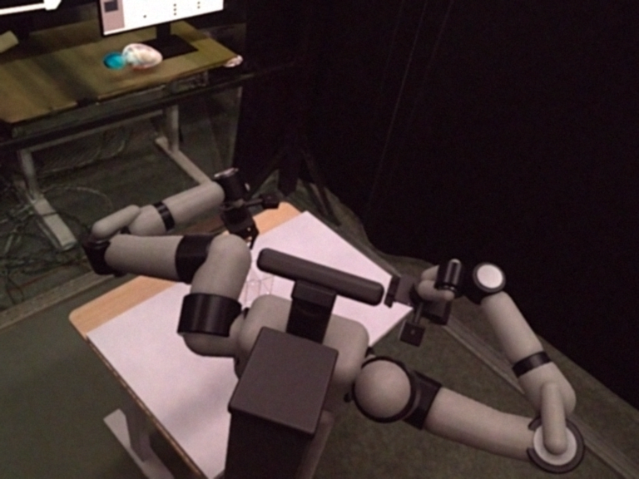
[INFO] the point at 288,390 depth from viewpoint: 66 centimeters.
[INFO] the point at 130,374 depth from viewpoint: 130 centimeters.
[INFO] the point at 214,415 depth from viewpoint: 127 centimeters.
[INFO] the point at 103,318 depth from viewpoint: 143 centimeters.
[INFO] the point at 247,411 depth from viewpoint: 64 centimeters.
